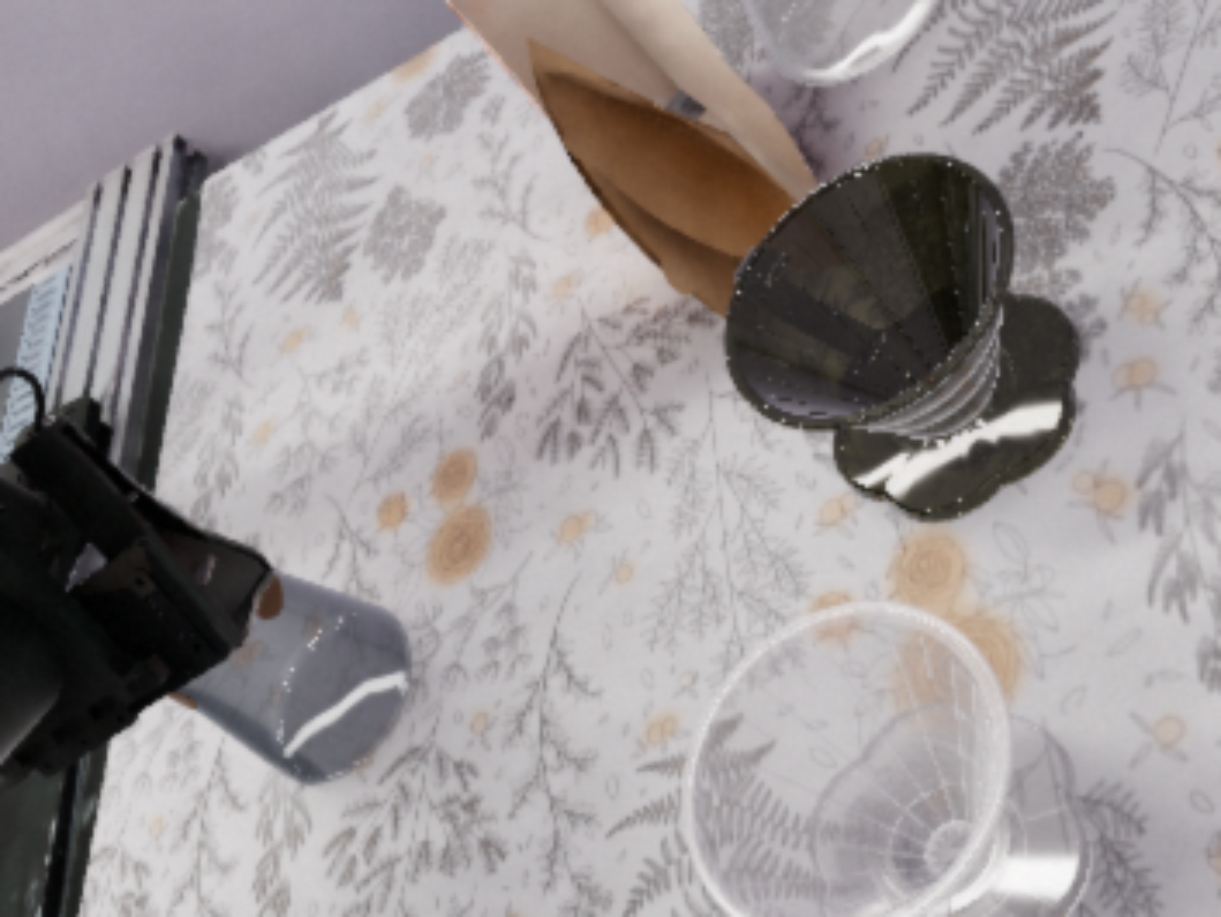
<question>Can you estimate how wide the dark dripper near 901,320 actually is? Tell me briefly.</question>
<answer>Roughly 87 mm.</answer>
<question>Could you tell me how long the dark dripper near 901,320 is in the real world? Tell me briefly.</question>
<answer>Roughly 125 mm at its longest.</answer>
